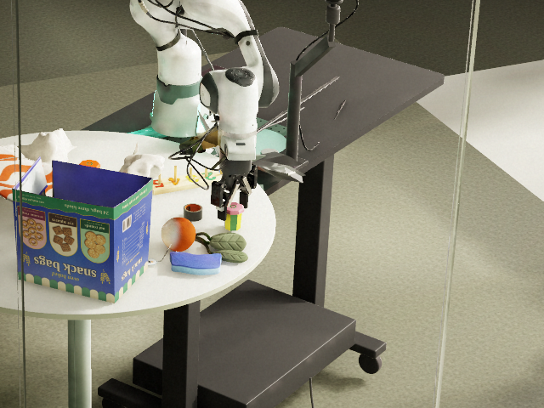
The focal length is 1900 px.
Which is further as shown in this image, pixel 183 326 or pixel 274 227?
pixel 183 326

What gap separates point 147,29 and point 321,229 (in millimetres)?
1140

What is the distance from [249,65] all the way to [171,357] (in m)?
1.195

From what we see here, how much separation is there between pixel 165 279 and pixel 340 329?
5.066ft

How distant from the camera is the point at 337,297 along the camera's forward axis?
20.602ft

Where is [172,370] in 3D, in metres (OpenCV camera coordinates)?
(-0.277, 0.464, 5.300)

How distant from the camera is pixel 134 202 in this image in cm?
408.1

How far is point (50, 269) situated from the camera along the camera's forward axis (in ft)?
13.547

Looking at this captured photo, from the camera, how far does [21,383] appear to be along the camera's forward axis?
5.744 metres

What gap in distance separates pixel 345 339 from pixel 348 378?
7.69 inches

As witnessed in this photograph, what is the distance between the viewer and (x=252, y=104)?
4260mm

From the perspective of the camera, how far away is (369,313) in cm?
620.1

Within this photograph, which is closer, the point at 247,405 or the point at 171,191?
the point at 171,191

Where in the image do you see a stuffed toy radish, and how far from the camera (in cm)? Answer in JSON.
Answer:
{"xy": [235, 243], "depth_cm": 433.3}

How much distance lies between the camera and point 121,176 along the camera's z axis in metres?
4.163

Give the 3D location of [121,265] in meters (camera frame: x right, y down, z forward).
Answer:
(-0.326, 0.133, 4.095)

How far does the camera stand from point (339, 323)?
5703 millimetres

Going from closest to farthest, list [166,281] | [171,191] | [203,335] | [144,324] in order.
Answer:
[166,281] < [171,191] < [203,335] < [144,324]
